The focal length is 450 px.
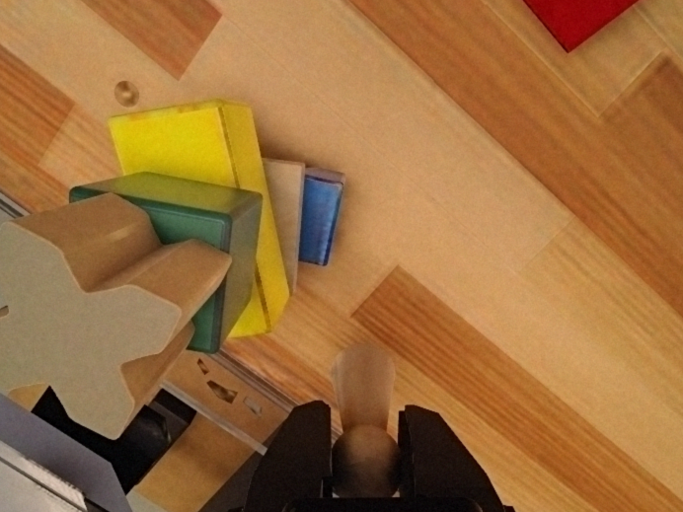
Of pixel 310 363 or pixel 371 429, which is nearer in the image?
pixel 371 429

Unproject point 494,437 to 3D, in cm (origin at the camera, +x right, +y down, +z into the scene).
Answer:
(7.1, 8.4, 20.5)

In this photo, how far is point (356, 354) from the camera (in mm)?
157

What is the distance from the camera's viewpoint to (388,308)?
0.622 ft

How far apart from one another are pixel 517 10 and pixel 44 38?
0.549 feet

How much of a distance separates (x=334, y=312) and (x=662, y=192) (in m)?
0.137

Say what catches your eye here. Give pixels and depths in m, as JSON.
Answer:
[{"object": "blue block", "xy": [319, 223], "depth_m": 0.151}, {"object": "wooden pin", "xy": [357, 383], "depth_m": 0.143}, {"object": "wooden square plate", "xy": [289, 177], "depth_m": 0.138}]

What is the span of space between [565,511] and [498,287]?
0.406 feet

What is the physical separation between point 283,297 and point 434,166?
0.079 meters

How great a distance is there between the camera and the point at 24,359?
0.063m

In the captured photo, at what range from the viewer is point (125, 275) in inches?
2.57

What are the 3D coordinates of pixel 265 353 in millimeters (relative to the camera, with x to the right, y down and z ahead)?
(-33, 43, 198)

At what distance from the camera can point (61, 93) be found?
0.561ft

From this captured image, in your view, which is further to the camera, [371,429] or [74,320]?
[371,429]

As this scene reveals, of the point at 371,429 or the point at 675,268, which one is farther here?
the point at 675,268

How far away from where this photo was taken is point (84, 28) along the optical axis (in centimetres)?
16.5

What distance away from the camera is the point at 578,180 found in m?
0.171

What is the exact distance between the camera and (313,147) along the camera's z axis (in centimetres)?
17.2
